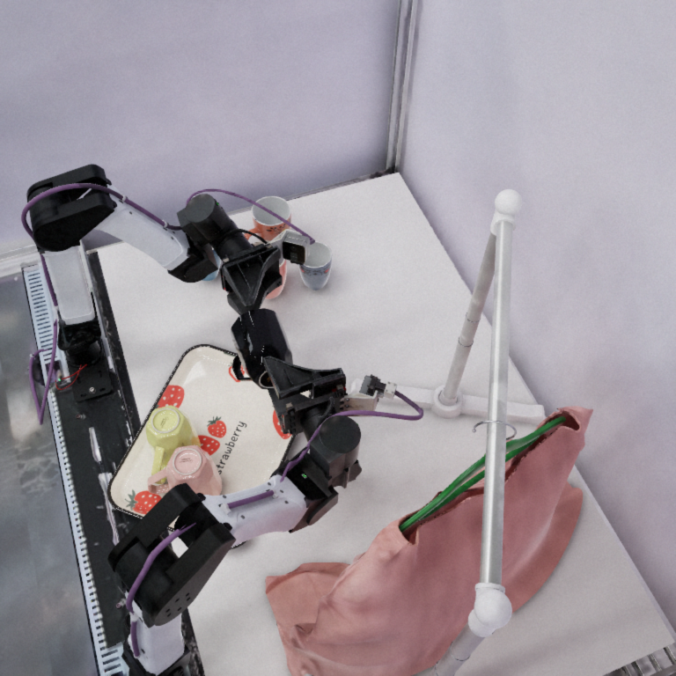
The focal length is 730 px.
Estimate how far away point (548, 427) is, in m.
0.878
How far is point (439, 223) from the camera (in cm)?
163.5
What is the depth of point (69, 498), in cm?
125.5
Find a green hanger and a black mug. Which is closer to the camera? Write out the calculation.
Green hanger: at (426, 511), depth ≈ 81.4 cm
Black mug: at (267, 337), depth ≈ 112.1 cm
Comparison: 81.4 < 112.1
Closer: green hanger
